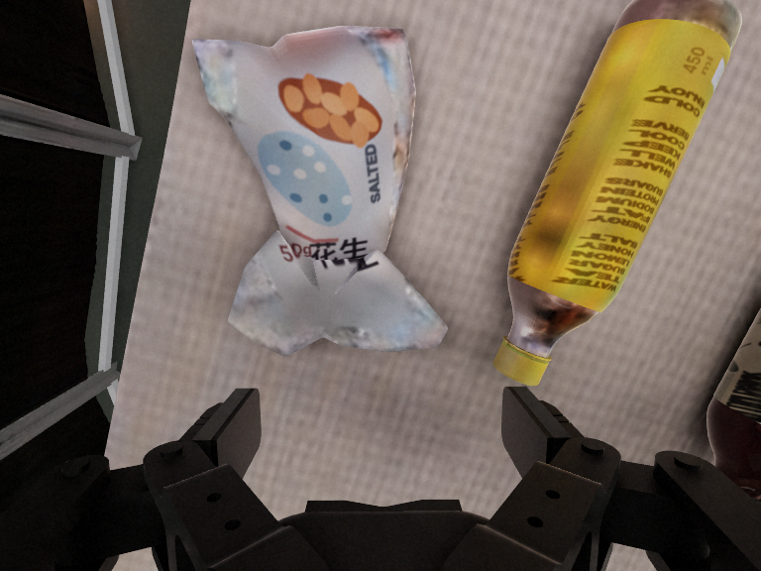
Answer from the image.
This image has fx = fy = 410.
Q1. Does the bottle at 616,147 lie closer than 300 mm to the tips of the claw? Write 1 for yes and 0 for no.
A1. 1

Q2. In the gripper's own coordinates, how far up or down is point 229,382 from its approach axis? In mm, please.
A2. 36 mm down.

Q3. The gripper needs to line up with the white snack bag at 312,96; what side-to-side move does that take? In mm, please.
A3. 35 mm left.

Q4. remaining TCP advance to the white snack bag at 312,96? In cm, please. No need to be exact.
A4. Roughly 8 cm.

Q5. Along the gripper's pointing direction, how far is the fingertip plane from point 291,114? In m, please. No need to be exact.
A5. Roughly 0.08 m.

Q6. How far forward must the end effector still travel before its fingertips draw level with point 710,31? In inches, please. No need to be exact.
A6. Roughly 2 in.

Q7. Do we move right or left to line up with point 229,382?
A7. Left.

